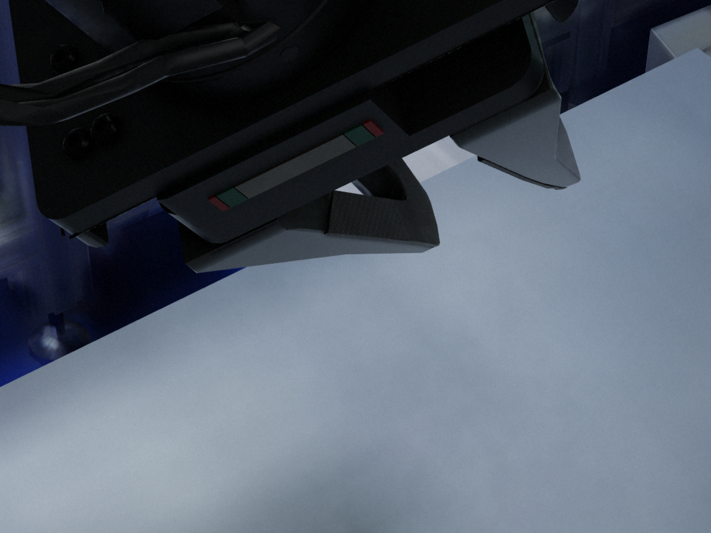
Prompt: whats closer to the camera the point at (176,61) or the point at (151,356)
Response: Checking the point at (176,61) against the point at (151,356), the one with less depth is the point at (176,61).

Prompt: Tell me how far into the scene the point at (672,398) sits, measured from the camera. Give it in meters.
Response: The point at (672,398) appears at a camera distance of 0.513 meters.

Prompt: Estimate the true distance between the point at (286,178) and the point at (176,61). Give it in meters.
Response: The point at (176,61) lies at a distance from the point at (286,178) of about 0.046 meters.

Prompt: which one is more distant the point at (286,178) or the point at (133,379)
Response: Given the point at (286,178) and the point at (133,379), the farther one from the lens is the point at (133,379).

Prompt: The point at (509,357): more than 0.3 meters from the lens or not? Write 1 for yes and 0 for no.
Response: 1

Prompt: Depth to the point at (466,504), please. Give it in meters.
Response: The point at (466,504) lies at roughly 0.488 meters from the camera.

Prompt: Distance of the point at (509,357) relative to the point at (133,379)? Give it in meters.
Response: The segment joining the point at (133,379) and the point at (509,357) has a length of 0.094 meters.

